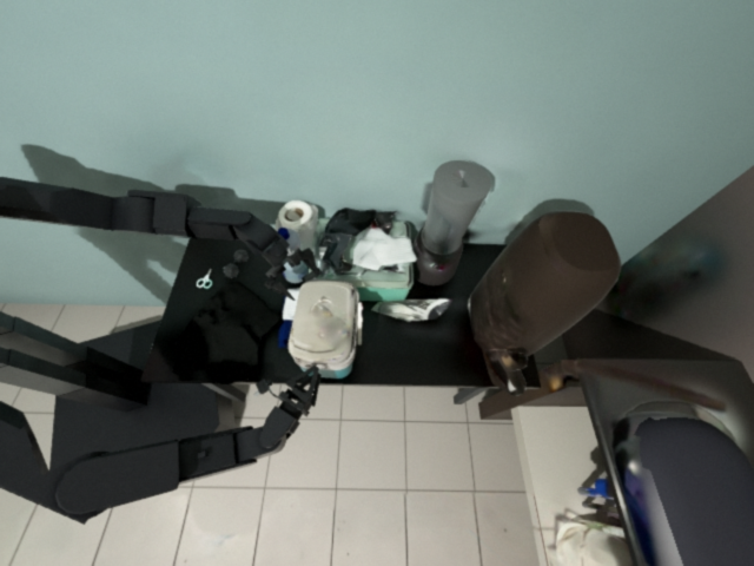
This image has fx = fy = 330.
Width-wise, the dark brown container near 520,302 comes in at 250mm.
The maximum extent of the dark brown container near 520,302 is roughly 488mm.
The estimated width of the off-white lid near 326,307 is 158mm.
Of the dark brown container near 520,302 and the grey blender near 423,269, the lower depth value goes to the dark brown container.
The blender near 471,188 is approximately 131mm in width.
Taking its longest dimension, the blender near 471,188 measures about 278mm.
